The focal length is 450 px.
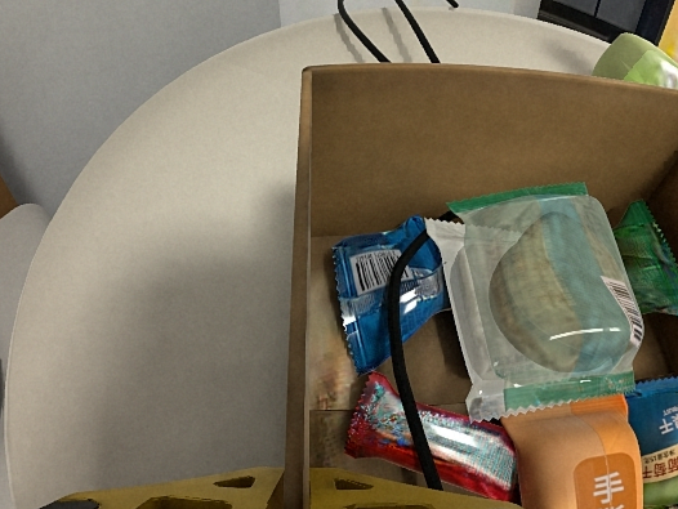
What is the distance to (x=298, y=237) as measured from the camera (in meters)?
0.080

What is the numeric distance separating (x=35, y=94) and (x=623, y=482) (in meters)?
0.945

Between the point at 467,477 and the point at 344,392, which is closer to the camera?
the point at 467,477

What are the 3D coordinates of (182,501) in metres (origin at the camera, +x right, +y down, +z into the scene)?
(-0.020, 0.032, 0.050)

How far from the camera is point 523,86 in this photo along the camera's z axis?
120 millimetres

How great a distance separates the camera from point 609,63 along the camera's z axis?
212 millimetres

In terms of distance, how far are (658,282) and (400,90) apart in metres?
0.114

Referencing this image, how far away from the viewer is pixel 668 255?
0.137 metres

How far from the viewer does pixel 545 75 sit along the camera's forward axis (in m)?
0.116

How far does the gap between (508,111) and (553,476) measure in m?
0.107

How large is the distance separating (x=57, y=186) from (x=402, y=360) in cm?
94.3

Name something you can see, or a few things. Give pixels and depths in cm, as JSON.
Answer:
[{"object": "black cord", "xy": [392, 315], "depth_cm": 13.7}, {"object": "round biscuit pack", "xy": [551, 303], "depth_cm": 11.2}, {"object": "white snack packet", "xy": [467, 313], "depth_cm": 13.6}]

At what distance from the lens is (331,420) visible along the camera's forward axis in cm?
14.2

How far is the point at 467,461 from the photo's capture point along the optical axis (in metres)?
0.117

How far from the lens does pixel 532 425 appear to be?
11.8 centimetres

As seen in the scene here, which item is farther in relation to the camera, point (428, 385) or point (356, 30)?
point (356, 30)

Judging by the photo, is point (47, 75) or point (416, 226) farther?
point (47, 75)

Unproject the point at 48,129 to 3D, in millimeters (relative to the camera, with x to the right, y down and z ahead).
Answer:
(-572, -250, 740)
